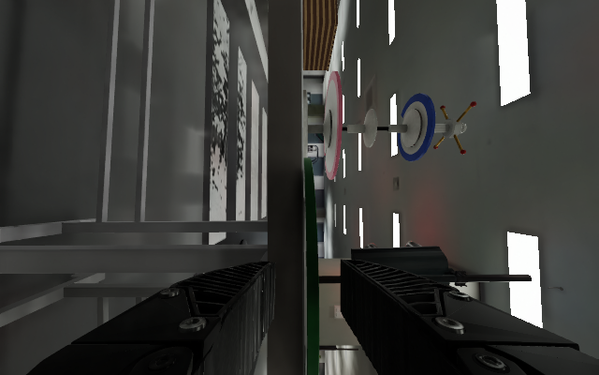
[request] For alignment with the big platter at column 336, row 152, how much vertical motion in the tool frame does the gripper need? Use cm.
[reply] I'd say 14.8 cm up.
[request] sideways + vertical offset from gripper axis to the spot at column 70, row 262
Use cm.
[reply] It's 29.0 cm to the left and 2.1 cm down.
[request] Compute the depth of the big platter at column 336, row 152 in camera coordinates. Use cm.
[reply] The depth is 37.6 cm.
